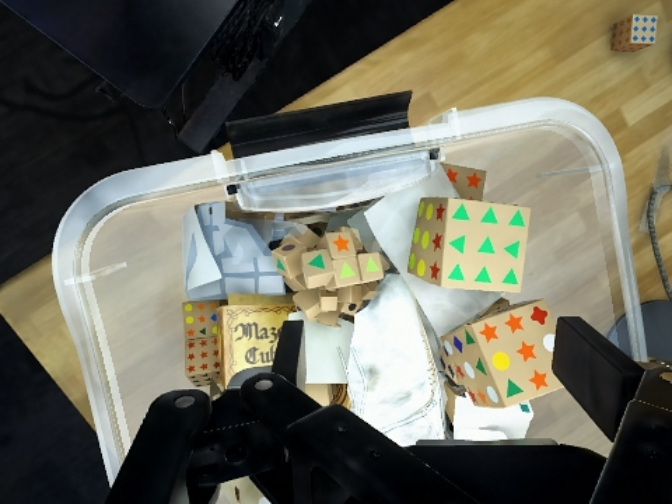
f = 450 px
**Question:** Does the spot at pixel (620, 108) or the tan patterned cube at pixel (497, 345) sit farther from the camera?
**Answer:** The spot at pixel (620, 108) is further away.

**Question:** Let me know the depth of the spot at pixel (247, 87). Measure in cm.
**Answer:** 112 cm.

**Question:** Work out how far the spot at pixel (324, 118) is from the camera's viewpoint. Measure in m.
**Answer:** Depth: 0.28 m.

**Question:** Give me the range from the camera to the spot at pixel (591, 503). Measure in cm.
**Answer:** The camera is 7 cm from the spot at pixel (591, 503).

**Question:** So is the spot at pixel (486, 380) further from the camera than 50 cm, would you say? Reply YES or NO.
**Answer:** NO

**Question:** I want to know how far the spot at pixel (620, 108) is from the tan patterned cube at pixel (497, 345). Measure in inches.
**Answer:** The distance is about 16 in.

